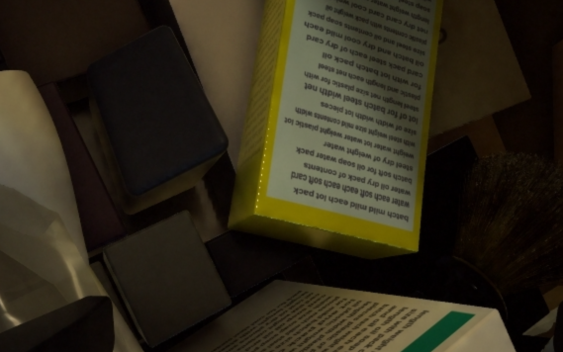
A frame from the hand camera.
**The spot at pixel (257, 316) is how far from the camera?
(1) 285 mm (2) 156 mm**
2

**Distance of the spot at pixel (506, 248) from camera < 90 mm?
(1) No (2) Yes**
1

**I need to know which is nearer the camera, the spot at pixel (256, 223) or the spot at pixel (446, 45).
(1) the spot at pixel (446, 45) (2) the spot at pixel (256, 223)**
2

